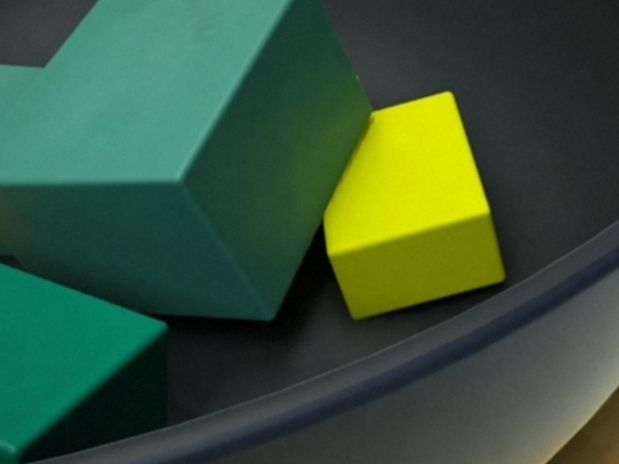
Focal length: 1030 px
camera to the yellow block at 395,184 distance pls
Approximately 5.4 inches
please estimate depth for the large green block at 157,114
Approximately 4.8 inches
Estimate how far from the lens point 199,392 is.
Approximately 5.3 inches
the depth at point 62,407?
Approximately 4.0 inches
Distance of point 252,188 from camera < 2.5 inches? Yes or no?
No
